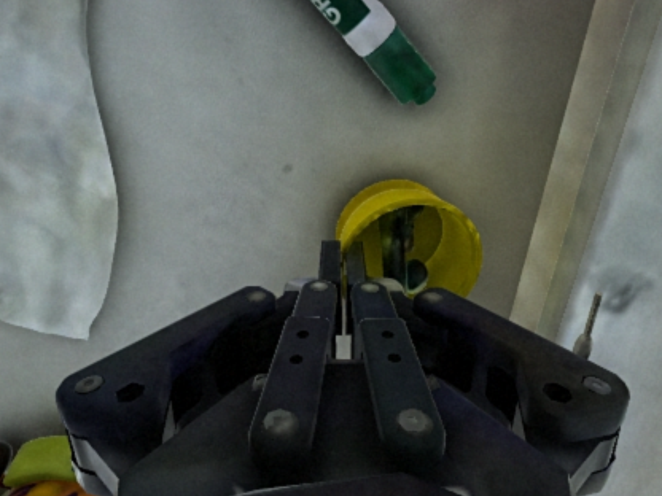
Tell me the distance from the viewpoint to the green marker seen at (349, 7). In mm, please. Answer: 144 mm
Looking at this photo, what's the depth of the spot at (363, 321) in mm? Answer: 116 mm
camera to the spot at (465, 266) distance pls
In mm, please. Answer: 188 mm
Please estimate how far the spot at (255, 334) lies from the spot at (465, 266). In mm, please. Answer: 98 mm
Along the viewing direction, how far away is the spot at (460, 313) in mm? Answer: 125 mm
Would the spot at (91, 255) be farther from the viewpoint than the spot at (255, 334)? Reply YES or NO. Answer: YES
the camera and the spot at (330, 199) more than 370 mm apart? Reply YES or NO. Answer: NO
